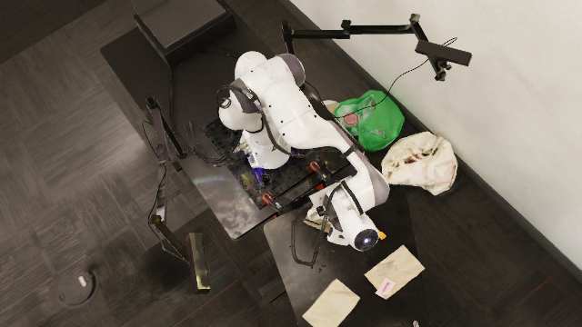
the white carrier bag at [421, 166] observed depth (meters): 3.1
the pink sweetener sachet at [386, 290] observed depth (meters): 1.9
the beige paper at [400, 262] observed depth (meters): 2.0
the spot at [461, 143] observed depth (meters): 3.0
